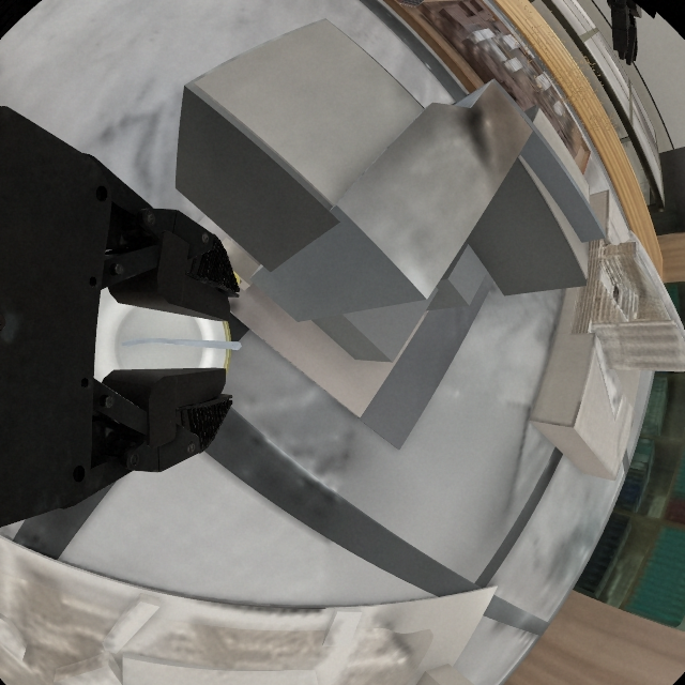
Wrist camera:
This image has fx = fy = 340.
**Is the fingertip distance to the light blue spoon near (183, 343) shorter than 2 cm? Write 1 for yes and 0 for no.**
0

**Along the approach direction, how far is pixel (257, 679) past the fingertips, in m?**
0.075 m forward.

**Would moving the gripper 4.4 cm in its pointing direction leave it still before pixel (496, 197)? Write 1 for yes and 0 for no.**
1

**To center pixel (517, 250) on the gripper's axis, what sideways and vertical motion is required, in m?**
The gripper should go 0.215 m right and 0.085 m up.

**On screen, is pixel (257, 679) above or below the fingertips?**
Pixel (257, 679) appears below the fingertips in the camera image.

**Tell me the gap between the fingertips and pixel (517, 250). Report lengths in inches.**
9.9 in away.

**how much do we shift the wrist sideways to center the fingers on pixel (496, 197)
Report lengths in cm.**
18.7 cm right, approximately.

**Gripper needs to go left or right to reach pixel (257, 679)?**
Left, no doubt.

